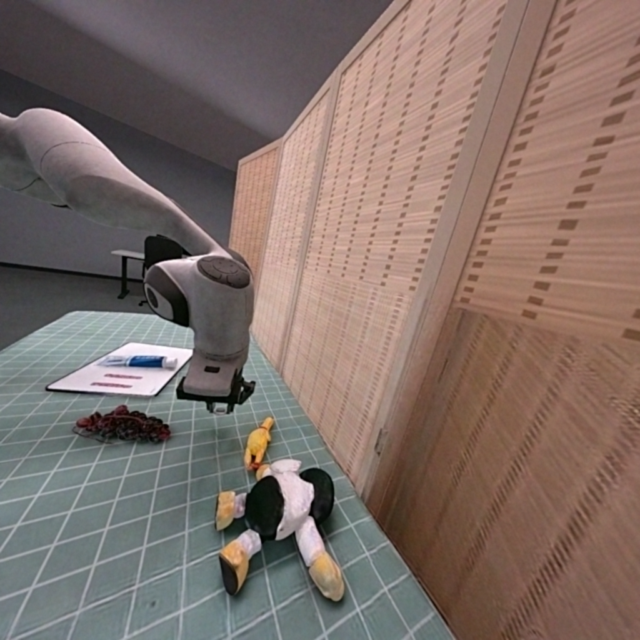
the small whiteboard seen at <144, 390> depth value	54.3 centimeters.
the spot at pixel <282, 224> depth value	90.4 centimeters.
camera depth of the spot at pixel <575, 572>	19.7 centimeters.
the spot at pixel <540, 394> z distance from camera	22.5 centimeters.
the spot at pixel <282, 224> / the small whiteboard seen at <144, 390> distance	74.9 centimeters.
camera range to the yellow rubber chicken seen at <258, 438>	44.7 centimeters.
depth of the spot at pixel <354, 497>	40.2 centimeters.
